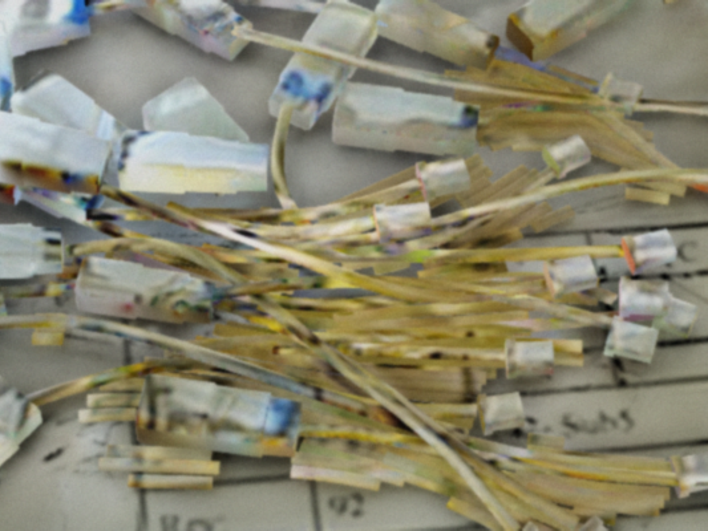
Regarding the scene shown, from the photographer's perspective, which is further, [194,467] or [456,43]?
[456,43]

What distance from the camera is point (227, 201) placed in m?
0.552

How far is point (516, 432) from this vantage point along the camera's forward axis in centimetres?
52.2

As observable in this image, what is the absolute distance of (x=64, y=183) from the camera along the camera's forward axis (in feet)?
1.725

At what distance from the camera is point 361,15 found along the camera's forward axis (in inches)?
22.35

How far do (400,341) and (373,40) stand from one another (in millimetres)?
79

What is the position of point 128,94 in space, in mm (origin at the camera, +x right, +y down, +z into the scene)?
(-51, -38, 568)

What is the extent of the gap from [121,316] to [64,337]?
14mm

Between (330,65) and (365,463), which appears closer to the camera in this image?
(365,463)

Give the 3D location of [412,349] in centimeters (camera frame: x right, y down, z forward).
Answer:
(1.2, 1.8, 52.7)

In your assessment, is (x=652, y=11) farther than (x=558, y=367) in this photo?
Yes

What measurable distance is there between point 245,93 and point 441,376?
86 mm

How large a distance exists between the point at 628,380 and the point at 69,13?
15.1cm

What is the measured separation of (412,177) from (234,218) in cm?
4.4

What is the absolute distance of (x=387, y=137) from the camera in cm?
55.3

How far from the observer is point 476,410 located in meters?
0.519

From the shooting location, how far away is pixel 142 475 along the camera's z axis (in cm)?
51.3

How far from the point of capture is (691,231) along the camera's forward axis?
1.801 feet

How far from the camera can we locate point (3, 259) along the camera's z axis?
53.2 centimetres

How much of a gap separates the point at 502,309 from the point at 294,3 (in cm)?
9.1

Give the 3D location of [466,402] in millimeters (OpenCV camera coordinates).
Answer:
(23, 28, 523)
